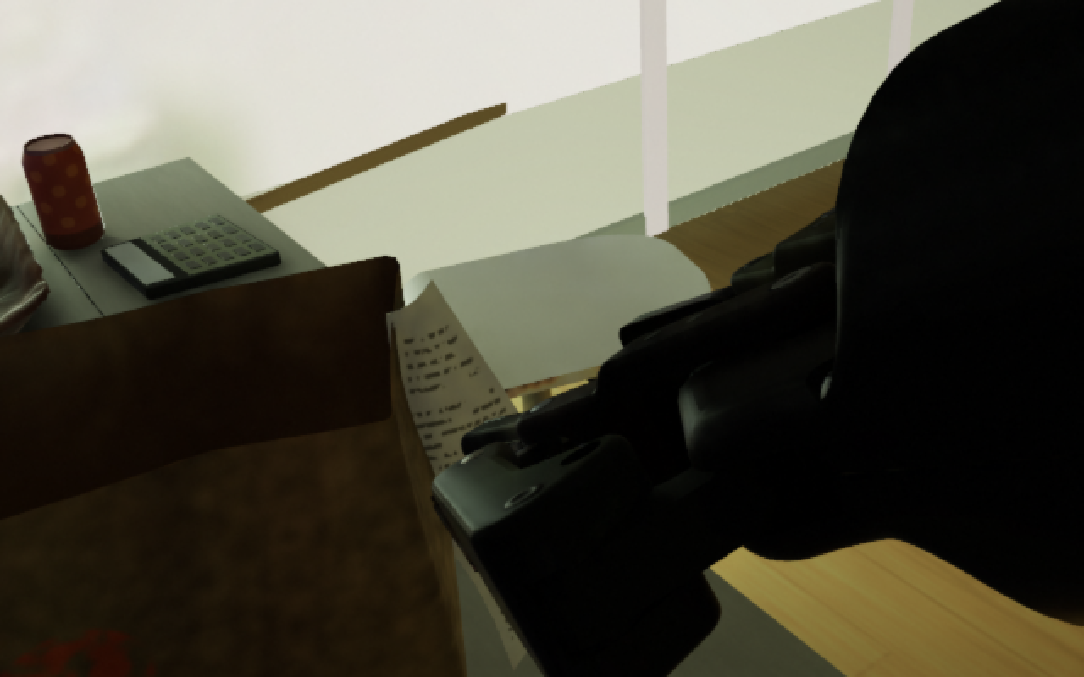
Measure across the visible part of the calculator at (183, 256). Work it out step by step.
Physical size ~ 14.8 cm
Opposite edges: (120, 274), (255, 237)
Size in pixels = sqrt((255 - 120)**2 + (274 - 237)**2) = 140 px
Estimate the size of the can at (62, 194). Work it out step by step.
Physical size ~ 13.1 cm
Opposite edges: (46, 135), (78, 248)
Size in pixels = sqrt((78 - 46)**2 + (248 - 135)**2) = 117 px
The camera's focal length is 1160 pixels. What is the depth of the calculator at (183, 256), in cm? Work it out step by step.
Depth = focal length * physical size / size in pixels = 1160 * 14.8 / 140 = 122.6 cm
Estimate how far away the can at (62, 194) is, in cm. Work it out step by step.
Depth = focal length * physical size / size in pixels = 1160 * 13.1 / 117 = 129.9 cm
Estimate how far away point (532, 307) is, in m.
1.600
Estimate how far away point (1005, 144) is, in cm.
10.6
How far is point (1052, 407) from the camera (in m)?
0.102
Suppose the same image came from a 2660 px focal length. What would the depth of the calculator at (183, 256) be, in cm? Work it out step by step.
Depth = focal length * physical size / size in pixels = 2660 * 14.8 / 140 = 281.2 cm
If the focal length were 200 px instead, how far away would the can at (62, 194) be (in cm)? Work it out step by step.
Depth = focal length * physical size / size in pixels = 200 * 13.1 / 117 = 22.4 cm
